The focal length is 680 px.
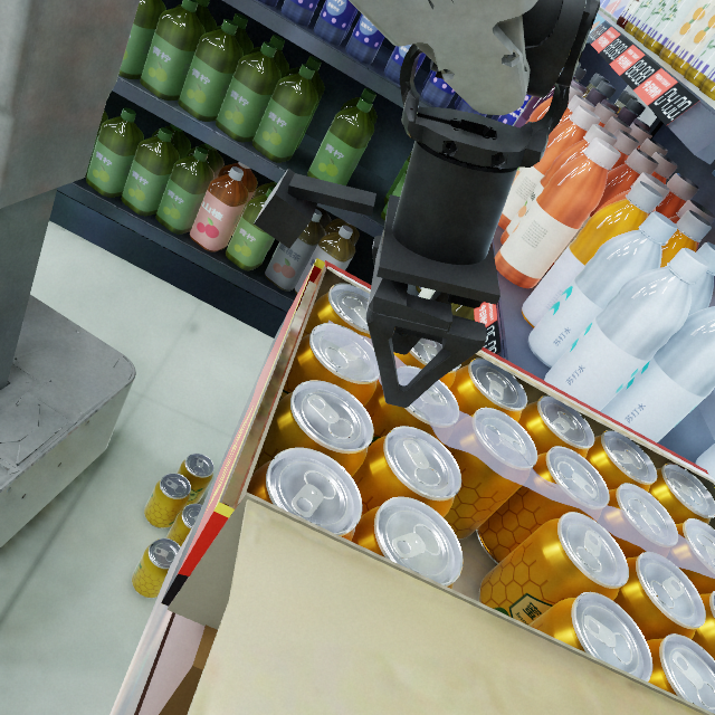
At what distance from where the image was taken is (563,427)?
567 mm

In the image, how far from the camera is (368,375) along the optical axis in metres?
0.476

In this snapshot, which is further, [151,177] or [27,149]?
[151,177]

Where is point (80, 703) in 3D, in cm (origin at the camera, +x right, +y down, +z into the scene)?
(-40.2, 50.2, 99.5)

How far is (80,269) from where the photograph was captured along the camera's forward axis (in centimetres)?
170.0

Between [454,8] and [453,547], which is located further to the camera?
[453,547]

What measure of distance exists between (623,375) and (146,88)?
1351mm

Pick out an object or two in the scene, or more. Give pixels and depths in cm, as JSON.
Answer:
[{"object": "big lime bottle", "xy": [258, 87], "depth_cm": 154.3}]

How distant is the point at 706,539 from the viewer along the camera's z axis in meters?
0.557

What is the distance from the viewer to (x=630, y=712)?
1.144ft

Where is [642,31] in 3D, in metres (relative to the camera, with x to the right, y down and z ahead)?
(0.403, -0.459, 0.966)

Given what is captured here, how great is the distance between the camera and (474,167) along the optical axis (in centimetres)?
34.7

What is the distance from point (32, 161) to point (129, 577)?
727 mm

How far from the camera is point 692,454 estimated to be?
30.16 inches

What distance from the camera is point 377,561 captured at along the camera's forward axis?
0.338 meters

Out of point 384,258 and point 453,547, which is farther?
point 453,547

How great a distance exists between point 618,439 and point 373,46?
1163mm

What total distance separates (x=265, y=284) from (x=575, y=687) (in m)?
1.547
